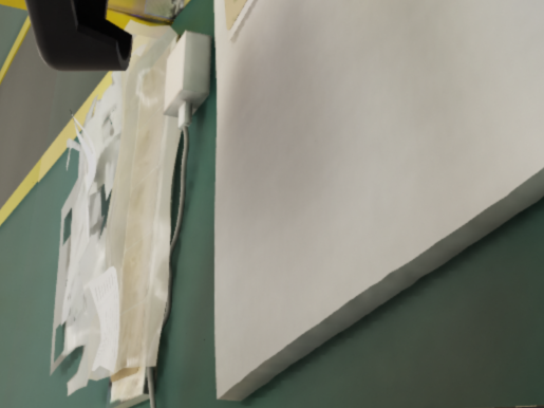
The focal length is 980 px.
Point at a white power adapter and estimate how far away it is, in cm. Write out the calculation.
Pixel: (192, 72)
Edge pixels: (186, 101), (190, 30)
Span in the image = sqrt((190 - 186)^2 + (101 - 30)^2) = 71 px
Physical span ≈ 5.6 cm
Depth = focal length * physical span / span in the image = 980 * 5.6 / 71 = 77.3 cm
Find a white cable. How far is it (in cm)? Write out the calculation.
Pixel: (183, 203)
Edge pixels: (166, 324), (188, 128)
Span in the image = sqrt((188 - 166)^2 + (324 - 128)^2) = 197 px
Physical span ≈ 14.5 cm
Depth = focal length * physical span / span in the image = 980 * 14.5 / 197 = 72.1 cm
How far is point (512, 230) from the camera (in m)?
0.36
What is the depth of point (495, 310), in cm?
36.3
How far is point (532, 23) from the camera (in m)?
0.35
